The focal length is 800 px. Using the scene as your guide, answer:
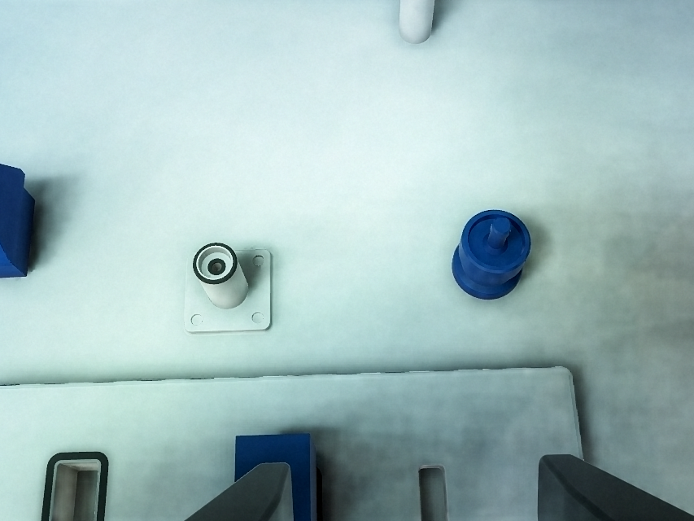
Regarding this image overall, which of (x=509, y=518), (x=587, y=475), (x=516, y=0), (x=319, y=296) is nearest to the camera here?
(x=587, y=475)

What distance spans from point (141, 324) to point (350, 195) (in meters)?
0.05

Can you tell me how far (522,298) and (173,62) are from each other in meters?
0.10

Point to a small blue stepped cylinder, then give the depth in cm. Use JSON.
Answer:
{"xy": [474, 268], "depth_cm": 15.4}

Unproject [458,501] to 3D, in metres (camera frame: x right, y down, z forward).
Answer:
(0.020, 0.043, 0.142)

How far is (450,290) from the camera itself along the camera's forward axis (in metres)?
0.17

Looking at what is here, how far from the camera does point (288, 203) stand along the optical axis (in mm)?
174

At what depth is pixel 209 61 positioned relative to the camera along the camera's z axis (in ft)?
0.62

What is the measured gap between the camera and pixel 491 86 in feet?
0.60

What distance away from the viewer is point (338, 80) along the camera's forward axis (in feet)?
0.61

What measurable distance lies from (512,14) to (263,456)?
0.12m

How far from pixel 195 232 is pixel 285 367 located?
0.04m

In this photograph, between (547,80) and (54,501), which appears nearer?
(54,501)

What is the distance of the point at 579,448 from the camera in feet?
0.48

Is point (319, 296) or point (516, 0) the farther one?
point (516, 0)

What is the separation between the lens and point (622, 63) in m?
0.18

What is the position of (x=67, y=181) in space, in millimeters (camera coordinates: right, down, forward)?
(-62, -17, 178)

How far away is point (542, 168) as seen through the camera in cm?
17.6
